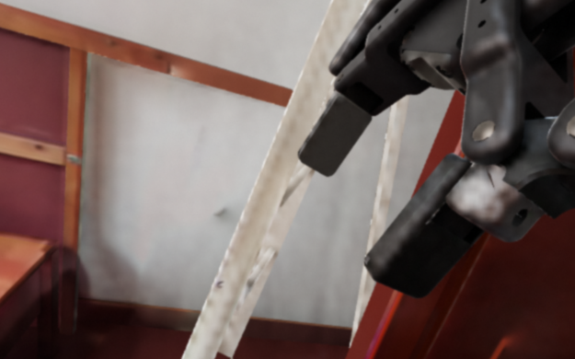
Behind the point at (537, 14), at a greater camera distance, sits the point at (341, 130), by 8.3 centimeters.
Behind the point at (304, 77), at a greater camera distance, sits the point at (200, 327), by 12.8 centimeters.
Behind the point at (442, 67), at a greater camera distance, sits the point at (252, 250), by 55.5 centimeters.
Along the camera's viewing axis, the point at (225, 324) is 70.6 centimeters out.
The distance from the point at (252, 250) to the point at (442, 67) is 59.6 centimeters.
The segment joining the point at (537, 14) and the point at (200, 327) has a length of 76.5 centimeters.
